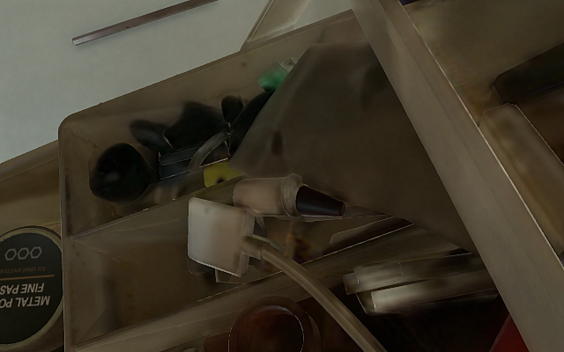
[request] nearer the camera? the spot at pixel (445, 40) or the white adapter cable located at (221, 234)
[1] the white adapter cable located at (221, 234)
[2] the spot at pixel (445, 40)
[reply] 2
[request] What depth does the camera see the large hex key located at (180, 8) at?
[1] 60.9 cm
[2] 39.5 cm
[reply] 2
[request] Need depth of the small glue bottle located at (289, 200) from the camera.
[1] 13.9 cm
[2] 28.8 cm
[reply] 1
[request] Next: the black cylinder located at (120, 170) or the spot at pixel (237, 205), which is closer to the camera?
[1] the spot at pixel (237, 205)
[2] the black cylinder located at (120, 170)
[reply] 1
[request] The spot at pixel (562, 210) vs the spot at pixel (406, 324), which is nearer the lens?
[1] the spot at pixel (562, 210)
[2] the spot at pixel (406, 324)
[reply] 1
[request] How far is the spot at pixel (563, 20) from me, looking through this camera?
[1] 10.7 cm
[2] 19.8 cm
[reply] 1
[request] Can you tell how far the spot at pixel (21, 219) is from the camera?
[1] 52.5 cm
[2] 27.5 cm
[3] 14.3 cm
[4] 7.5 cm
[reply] 2
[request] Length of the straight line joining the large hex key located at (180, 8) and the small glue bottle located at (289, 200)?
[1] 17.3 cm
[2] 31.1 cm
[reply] 2
